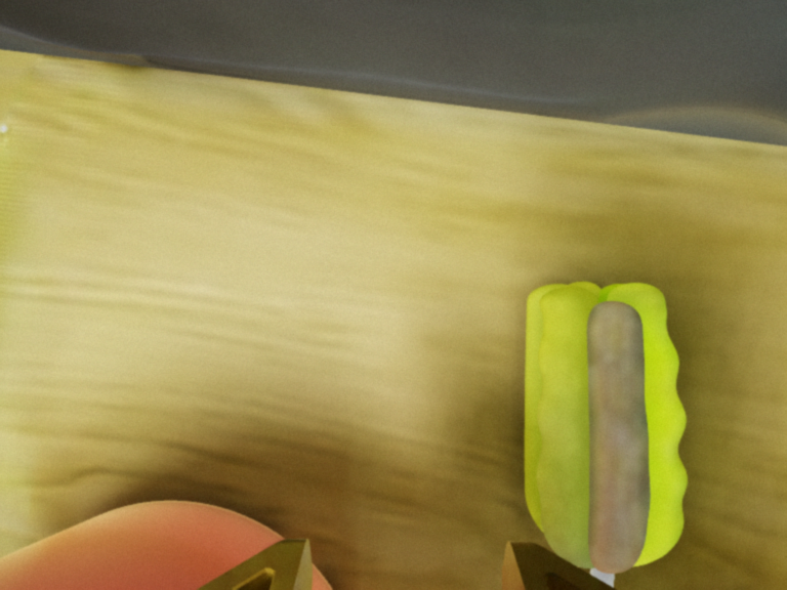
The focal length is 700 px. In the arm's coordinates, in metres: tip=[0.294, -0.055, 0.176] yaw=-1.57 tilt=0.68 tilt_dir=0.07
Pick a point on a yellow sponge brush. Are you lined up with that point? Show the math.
Yellow sponge brush: pixel (620, 469)
Going straight down, the gripper lands at: (420, 395)
Error right in the image: about 0.065 m
Error up in the image: about -0.014 m
Image right, in the arm's axes = (cos(yaw), sin(yaw)) = (cos(-1.57), sin(-1.57)) = (0.001, -1.000)
Image up, in the arm's axes = (-sin(yaw), cos(yaw)) = (1.000, 0.001)
Move = error right * image right + error up * image up = 0.065 * (0.001, -1.000) + (-0.014) * (1.000, 0.001) = (-0.014, -0.065) m
New position = tip + move = (0.294, -0.055) + (-0.014, -0.065) = (0.280, -0.120) m
Length of the move = sqrt((-0.014)^2 + (-0.065)^2) = 0.066 m
Lined up (within 0.02 m)? 0.066 >= 0.02, so no
